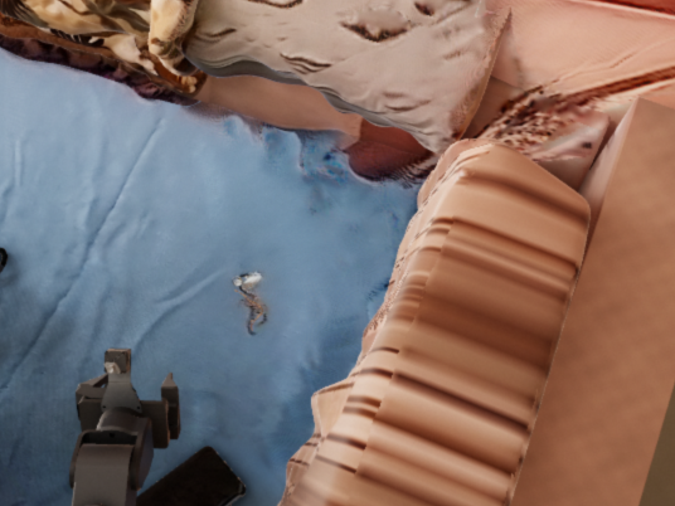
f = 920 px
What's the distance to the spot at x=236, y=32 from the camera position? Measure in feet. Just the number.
4.0

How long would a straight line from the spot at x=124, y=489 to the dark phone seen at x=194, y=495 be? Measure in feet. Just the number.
1.0

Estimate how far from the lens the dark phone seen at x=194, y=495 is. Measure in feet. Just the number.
4.2

